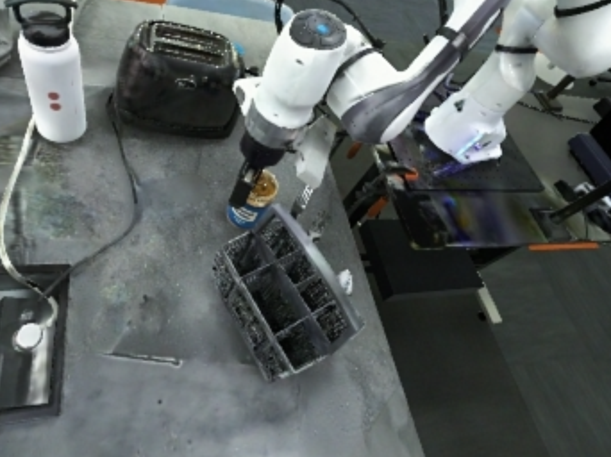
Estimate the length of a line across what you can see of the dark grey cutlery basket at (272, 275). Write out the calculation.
True size: about 24.2 cm
Edge pixels: (242, 233), (321, 360)
Apparent size = sqrt((321 - 242)^2 + (360 - 233)^2) = 150 px
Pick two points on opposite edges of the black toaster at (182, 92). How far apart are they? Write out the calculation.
True size: about 22.5 cm
Edge pixels: (172, 135), (199, 28)
Apparent size = sqrt((199 - 172)^2 + (135 - 28)^2) = 110 px
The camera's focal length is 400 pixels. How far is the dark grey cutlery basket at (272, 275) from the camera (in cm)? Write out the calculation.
Depth = focal length * true size / apparent size = 400 * 24.2 / 150 = 64.5 cm
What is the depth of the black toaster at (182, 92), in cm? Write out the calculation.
Depth = focal length * true size / apparent size = 400 * 22.5 / 110 = 81.8 cm
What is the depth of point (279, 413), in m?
0.635
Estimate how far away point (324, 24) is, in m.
0.476
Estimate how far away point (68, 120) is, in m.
0.751
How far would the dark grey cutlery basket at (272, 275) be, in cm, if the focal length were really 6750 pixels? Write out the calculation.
Depth = focal length * true size / apparent size = 6750 * 24.2 / 150 = 1089.0 cm
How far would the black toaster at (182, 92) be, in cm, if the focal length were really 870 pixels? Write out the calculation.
Depth = focal length * true size / apparent size = 870 * 22.5 / 110 = 178.0 cm
